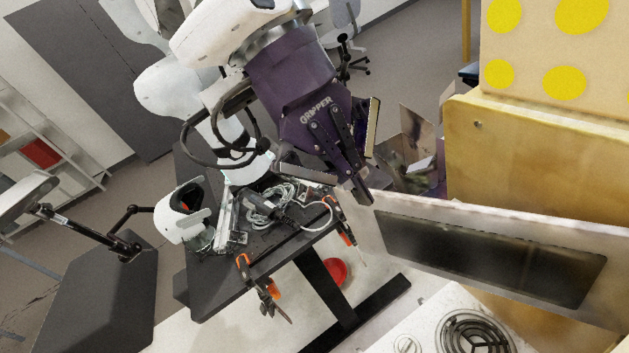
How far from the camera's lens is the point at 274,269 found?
2.086 feet

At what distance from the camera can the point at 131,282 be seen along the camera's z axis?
5.028 feet

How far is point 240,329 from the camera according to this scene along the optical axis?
131.0 centimetres

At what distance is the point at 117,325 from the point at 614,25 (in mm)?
1812

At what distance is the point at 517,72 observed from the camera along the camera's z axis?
0.280 m

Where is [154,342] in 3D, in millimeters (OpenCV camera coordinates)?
(-877, 908, 1434)

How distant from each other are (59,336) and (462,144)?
189.8 centimetres

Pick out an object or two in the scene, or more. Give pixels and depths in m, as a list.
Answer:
- vr headset (185, 201): 0.817 m
- grey cable (287, 199): 0.750 m
- microwave door (434, 243): 0.324 m

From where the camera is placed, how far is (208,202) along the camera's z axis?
0.942 metres

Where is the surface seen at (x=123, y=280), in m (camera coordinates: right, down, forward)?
(-1.082, 0.588, 1.487)

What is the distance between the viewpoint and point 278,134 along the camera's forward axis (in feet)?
0.807

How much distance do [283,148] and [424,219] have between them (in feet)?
0.592

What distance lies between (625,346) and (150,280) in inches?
81.68

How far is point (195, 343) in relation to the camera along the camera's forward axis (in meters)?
1.340

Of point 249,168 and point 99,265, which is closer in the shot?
point 249,168

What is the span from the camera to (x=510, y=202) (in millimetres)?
326

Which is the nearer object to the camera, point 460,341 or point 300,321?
point 460,341

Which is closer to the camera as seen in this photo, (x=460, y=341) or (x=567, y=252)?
(x=567, y=252)
